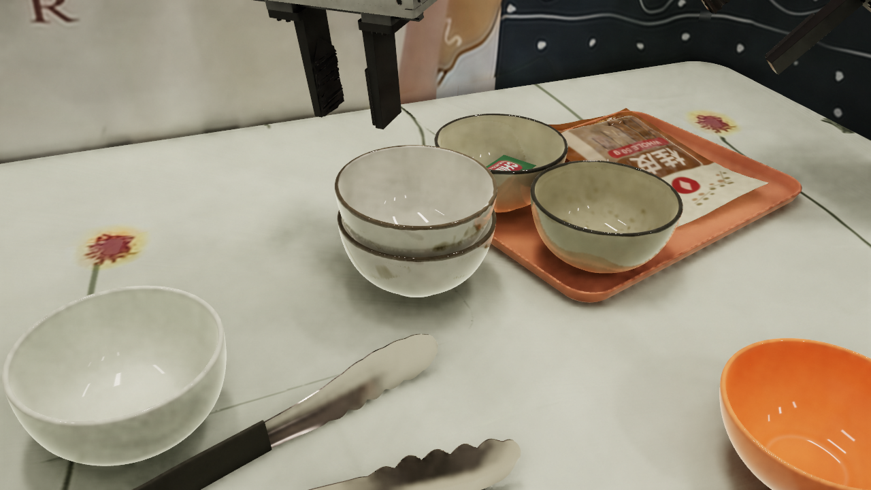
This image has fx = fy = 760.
Tell me how far into the scene the white bowl @ 62,386 sits, measured from the camera. Report lengths in millimetres.
Estimated at 448 mm.
Could a parallel gripper set to 60 mm close around the grey green bowl @ 614,235? (Y/N)
N.
How far away does the grey green bowl @ 614,235 sit from the point where this was shot in millimetres?
Depth: 530 mm.
